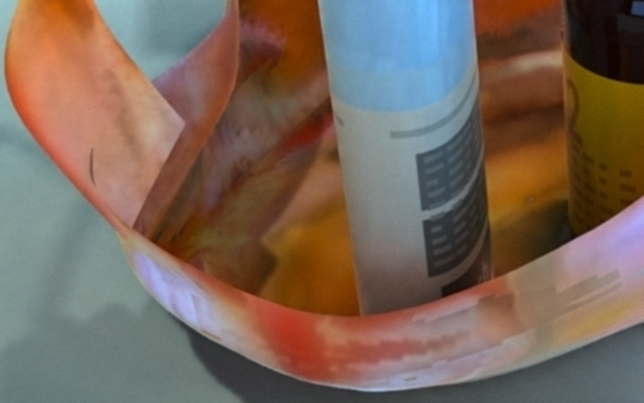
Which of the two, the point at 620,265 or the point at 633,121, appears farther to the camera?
the point at 633,121

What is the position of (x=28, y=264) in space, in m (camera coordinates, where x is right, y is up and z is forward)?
(-0.082, -0.018, 0.502)

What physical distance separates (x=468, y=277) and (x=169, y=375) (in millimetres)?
84

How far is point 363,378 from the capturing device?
402mm

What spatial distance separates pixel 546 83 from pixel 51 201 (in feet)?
0.501

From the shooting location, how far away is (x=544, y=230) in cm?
48.8

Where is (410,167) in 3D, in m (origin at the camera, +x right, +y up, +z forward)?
(0.020, 0.008, 0.401)

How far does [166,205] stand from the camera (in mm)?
469

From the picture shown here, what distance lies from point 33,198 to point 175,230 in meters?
0.058

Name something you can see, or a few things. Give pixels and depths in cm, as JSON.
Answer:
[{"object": "white cylindrical container", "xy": [422, 189], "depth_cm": 40.5}]

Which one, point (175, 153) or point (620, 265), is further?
point (175, 153)

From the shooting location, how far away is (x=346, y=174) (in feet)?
1.350

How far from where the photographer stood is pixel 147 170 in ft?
1.427

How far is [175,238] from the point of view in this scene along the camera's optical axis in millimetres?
491

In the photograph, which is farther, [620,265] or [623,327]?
[623,327]

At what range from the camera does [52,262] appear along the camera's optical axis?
0.502 m

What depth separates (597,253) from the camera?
395 mm

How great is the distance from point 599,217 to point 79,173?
0.435ft
